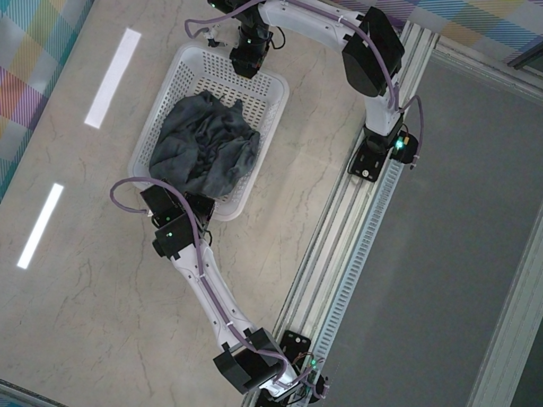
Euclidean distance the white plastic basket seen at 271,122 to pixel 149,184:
30.3 centimeters
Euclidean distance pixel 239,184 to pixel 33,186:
48.7 centimeters
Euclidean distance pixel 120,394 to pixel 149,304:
21.5 centimeters
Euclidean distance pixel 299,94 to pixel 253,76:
14.5 centimeters
